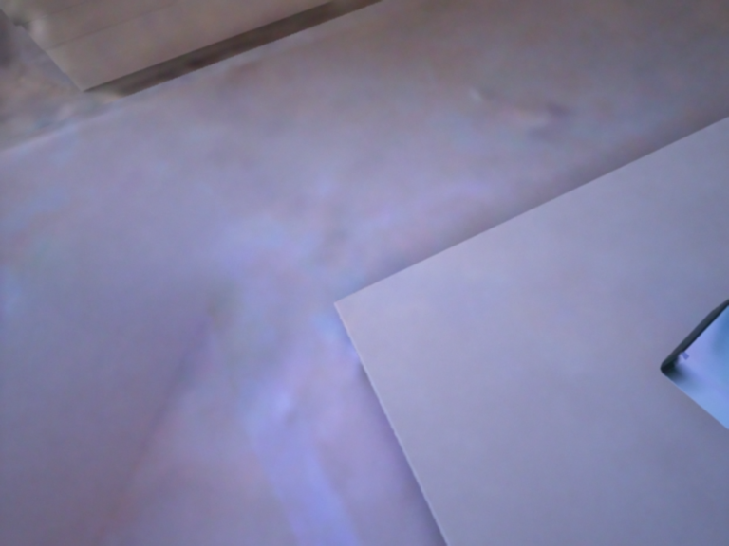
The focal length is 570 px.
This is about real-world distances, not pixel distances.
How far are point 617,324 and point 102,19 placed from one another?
0.171 meters

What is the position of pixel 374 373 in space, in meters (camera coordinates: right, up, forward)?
(0.002, -0.023, 0.132)

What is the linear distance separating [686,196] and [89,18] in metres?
0.176

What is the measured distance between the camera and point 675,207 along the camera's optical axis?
14.0 cm

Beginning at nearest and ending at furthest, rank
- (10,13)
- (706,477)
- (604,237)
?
(706,477), (604,237), (10,13)

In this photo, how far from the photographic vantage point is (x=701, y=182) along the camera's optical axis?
0.142 meters

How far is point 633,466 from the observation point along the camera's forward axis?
0.393 ft

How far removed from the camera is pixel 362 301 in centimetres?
13.9

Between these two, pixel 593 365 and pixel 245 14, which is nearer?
pixel 593 365

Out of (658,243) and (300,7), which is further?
(300,7)

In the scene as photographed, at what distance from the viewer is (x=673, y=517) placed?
0.116 metres

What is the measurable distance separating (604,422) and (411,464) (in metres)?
0.043

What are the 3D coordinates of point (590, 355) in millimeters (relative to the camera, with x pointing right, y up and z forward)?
(51, -19, 129)

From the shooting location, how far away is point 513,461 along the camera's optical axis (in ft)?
0.402

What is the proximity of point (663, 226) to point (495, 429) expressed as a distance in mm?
65

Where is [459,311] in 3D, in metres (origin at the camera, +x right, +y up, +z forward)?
(0.023, -0.009, 0.136)

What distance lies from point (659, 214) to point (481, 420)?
6.7cm

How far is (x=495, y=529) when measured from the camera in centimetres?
11.8

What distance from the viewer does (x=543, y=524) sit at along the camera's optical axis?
117mm

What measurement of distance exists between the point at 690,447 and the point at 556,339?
0.034m

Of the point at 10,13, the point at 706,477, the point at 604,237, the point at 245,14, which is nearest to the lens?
the point at 706,477

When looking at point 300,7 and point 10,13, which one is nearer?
point 10,13

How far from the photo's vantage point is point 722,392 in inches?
3.78
